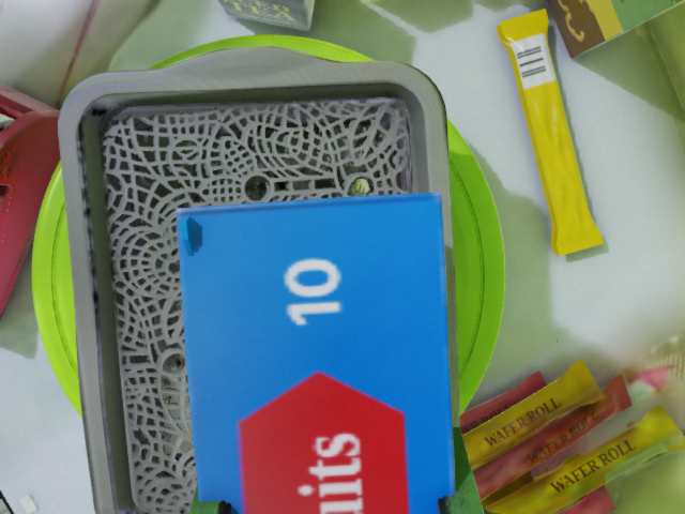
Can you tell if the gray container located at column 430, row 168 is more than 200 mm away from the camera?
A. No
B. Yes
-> B
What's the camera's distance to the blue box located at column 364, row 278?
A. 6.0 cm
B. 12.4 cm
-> B
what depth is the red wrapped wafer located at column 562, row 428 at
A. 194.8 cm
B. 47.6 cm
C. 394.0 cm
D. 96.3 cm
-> B
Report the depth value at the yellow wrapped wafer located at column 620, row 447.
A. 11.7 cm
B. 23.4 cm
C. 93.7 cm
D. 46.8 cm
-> D
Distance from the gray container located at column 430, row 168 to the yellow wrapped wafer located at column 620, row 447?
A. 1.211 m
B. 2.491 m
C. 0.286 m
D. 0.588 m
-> C
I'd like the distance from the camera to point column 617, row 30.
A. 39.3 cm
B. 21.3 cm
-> A
